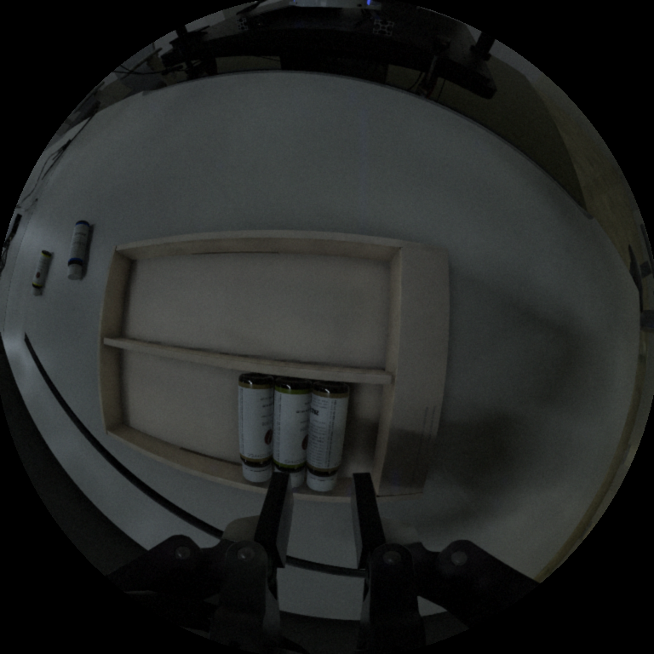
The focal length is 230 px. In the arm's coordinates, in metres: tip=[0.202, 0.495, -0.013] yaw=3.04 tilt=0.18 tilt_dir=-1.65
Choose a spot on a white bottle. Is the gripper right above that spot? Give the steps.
White bottle: at (324, 416)
Where the gripper would land: (323, 445)
Offset right in the picture ≈ 0.001 m
Offset up in the picture ≈ 0.019 m
Picture right, in the arm's axes = (cos(yaw), sin(yaw)) = (cos(3.04), sin(3.04)) = (-0.995, 0.101)
Picture up, in the arm's axes = (-sin(yaw), cos(yaw)) = (-0.101, -0.995)
Move = offset right × picture right + offset up × picture up = 0.001 × (-0.995, 0.101) + 0.019 × (-0.101, -0.995) = (-0.003, -0.019) m
New position = tip + move = (0.202, 0.495) + (-0.003, -0.019) = (0.199, 0.476) m
Length of the move = √((-0.003)² + (-0.019)²) = 0.019 m
Lined up (within 0.02 m)? 0.019 < 0.02, so yes
